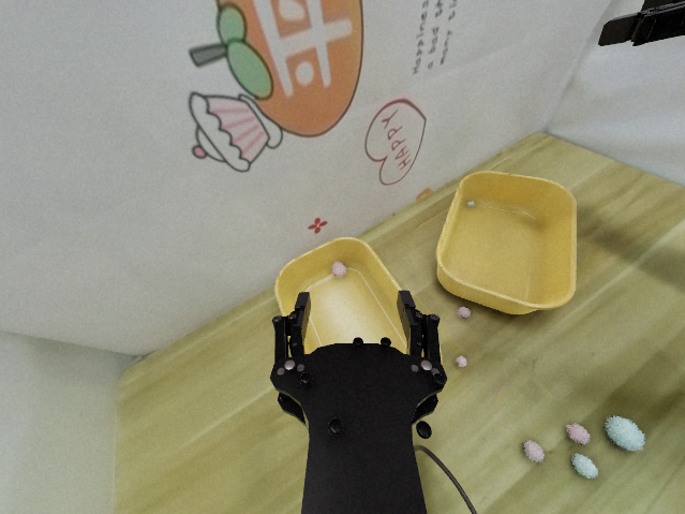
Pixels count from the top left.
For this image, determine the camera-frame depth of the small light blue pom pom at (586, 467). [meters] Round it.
The depth is 0.23 m.
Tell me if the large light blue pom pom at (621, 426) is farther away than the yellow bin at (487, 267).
No
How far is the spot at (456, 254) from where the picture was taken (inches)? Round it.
Estimated at 16 in.
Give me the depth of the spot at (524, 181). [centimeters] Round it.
Around 39 cm.
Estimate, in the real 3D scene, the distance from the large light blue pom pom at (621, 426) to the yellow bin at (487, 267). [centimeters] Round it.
Just about 22 cm.
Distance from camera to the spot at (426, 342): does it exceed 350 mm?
No
